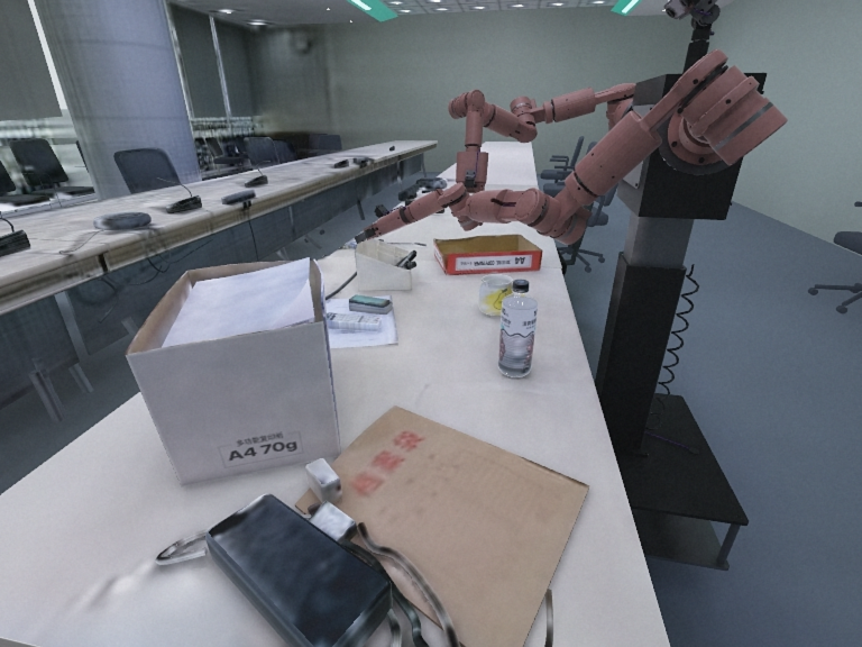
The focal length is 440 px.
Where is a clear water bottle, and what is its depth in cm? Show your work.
Pixel: (515, 307)
Edge pixels: (514, 377), (520, 293)
Apparent size = sqrt((520 - 514)**2 + (377 - 293)**2) = 84 px
Physical size ~ 17.0 cm
Depth = focal length * physical size / apparent size = 440 * 17.0 / 84 = 89.0 cm
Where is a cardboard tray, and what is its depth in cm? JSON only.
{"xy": [480, 249], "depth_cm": 166.7}
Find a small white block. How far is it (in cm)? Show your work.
Pixel: (331, 485)
Edge pixels: (310, 462), (337, 499)
Apparent size = sqrt((337 - 310)**2 + (499 - 462)**2) = 46 px
Physical size ~ 6.3 cm
Depth = focal length * physical size / apparent size = 440 * 6.3 / 46 = 60.3 cm
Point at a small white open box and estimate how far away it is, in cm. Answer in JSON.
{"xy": [370, 273], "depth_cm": 129.9}
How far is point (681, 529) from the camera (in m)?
1.287
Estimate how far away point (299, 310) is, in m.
0.628
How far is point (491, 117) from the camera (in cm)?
128.7
